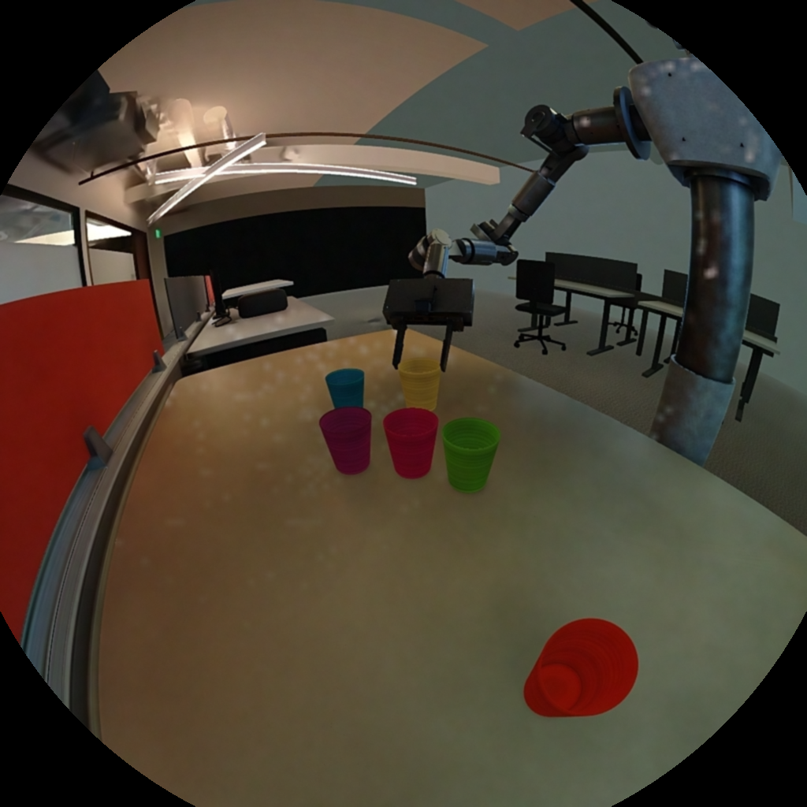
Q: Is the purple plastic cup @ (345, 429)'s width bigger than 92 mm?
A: no
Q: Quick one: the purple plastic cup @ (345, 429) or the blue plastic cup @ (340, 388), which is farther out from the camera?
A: the blue plastic cup
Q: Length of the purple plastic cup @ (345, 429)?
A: 102 mm
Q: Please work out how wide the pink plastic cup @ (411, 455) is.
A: 65 mm
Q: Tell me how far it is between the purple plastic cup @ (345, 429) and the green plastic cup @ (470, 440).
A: 191 mm
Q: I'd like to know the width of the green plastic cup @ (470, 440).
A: 63 mm
